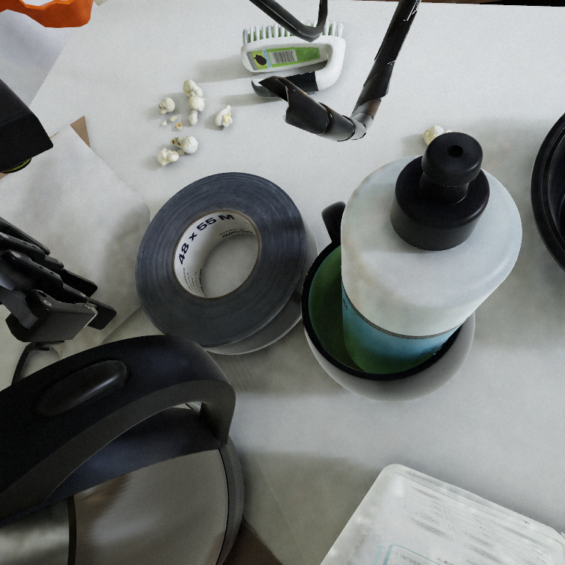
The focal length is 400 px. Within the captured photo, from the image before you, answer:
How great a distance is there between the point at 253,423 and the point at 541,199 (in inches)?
10.35

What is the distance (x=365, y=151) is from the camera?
14.57 inches

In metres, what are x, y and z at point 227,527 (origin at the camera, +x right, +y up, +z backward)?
(-0.037, -0.165, -0.271)

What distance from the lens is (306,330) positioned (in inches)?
8.83

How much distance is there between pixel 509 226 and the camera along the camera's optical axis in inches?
5.26

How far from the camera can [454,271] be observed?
0.428 ft

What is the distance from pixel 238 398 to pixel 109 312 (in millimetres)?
134

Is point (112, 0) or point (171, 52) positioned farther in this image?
point (112, 0)

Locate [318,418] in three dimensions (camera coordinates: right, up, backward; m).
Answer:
(0.028, -0.106, -0.314)

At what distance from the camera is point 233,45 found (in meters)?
0.47

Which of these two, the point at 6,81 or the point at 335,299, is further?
the point at 6,81

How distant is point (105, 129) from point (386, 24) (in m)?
0.34

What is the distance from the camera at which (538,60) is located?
344 mm

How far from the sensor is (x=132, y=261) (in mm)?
409

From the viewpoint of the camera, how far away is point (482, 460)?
0.27m

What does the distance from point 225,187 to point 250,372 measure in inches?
6.31

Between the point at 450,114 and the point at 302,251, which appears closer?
the point at 302,251
